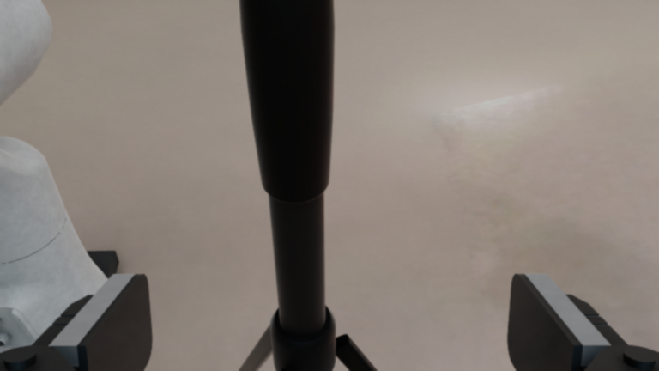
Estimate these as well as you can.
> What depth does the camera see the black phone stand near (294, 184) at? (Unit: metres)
0.264
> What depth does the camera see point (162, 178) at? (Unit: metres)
0.971
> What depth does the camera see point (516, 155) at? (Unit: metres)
1.013
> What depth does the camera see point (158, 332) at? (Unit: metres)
0.757
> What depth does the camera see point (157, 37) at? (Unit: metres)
1.310
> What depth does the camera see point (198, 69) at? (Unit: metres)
1.214
